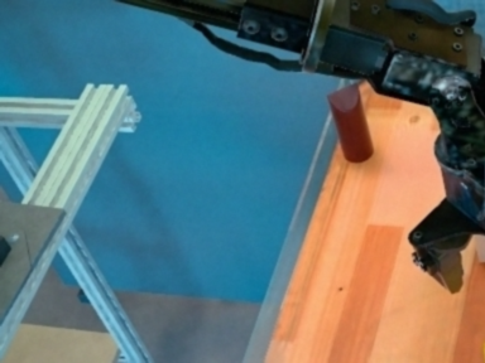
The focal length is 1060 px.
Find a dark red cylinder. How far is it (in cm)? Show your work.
Position in the image: (351, 120)
Opposite edges: (336, 128), (367, 120)
Span in pixels = sqrt((367 - 336)^2 + (128 - 120)^2) = 32 px
Actual span ≈ 2.7 cm
Depth = focal length * actual span / span in pixels = 1060 * 2.7 / 32 = 89.4 cm
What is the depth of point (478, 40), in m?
0.566
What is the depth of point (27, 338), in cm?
133.2
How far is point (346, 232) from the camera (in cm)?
85.7
